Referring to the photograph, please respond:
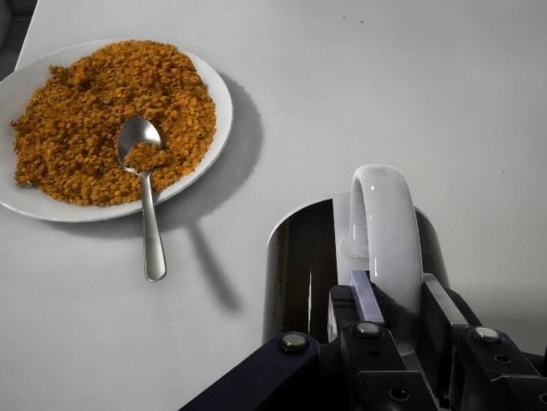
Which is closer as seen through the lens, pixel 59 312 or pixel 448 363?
pixel 448 363

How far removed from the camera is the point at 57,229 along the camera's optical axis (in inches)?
12.84

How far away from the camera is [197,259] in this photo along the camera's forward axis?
12.30 inches

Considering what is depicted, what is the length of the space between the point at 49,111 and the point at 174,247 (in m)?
0.15

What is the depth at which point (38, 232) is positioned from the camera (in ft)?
1.06

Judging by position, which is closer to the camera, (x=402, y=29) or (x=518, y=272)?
(x=518, y=272)

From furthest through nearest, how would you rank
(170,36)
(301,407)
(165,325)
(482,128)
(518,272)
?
1. (170,36)
2. (482,128)
3. (518,272)
4. (165,325)
5. (301,407)

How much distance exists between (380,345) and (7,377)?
0.780 feet

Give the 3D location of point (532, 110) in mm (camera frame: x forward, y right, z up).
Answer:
(398, 213, 78)

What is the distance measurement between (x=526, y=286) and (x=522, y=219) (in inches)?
2.07

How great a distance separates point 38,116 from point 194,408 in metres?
0.34

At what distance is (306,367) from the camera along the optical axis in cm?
10.7

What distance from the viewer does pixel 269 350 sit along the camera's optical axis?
0.11 m

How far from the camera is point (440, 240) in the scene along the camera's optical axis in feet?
1.06

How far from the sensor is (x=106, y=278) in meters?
0.30

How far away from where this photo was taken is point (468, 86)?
0.42 metres

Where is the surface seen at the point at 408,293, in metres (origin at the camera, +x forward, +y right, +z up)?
(0.147, 0.041, -0.026)

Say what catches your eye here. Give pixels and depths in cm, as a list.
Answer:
- metal spoon (160, 267): 26.9 cm
